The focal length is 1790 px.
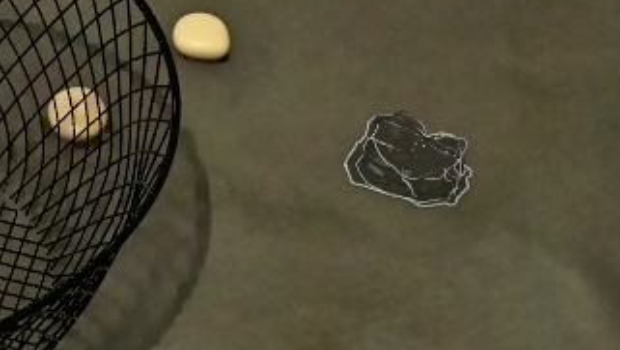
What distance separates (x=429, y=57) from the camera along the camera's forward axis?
2.469 ft

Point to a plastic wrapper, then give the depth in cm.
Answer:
(408,169), 69.8 cm

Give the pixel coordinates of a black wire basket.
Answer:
(45, 300)

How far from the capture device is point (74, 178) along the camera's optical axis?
2.277 ft

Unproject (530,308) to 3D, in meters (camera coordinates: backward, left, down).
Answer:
(-0.683, -0.084, 0.051)

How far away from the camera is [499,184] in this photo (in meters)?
0.717

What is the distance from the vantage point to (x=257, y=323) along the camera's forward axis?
66.5 cm

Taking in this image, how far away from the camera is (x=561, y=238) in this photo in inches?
27.74

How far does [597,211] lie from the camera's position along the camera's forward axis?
0.715 m

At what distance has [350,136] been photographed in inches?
28.45

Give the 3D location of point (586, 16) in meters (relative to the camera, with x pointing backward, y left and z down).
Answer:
(-0.777, -0.119, -0.069)

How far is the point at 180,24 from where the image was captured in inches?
28.86

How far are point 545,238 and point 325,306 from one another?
3.74 inches
